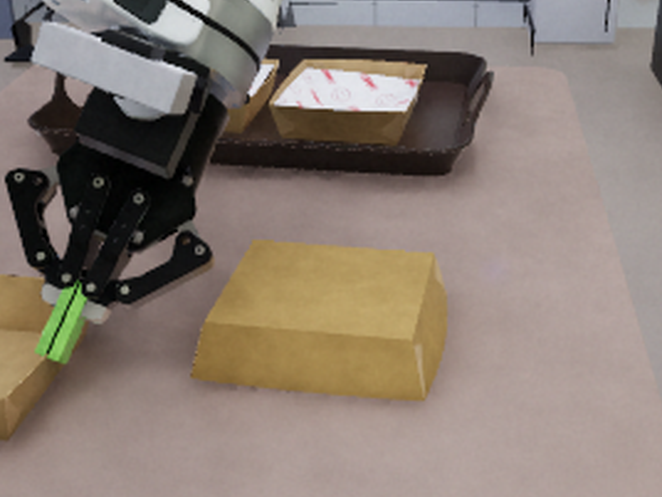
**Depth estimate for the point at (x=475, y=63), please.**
107.0 cm.

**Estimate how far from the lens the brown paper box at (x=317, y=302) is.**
61.3 cm.

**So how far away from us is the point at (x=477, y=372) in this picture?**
60.8 cm.

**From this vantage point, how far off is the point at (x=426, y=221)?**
79.5 cm.

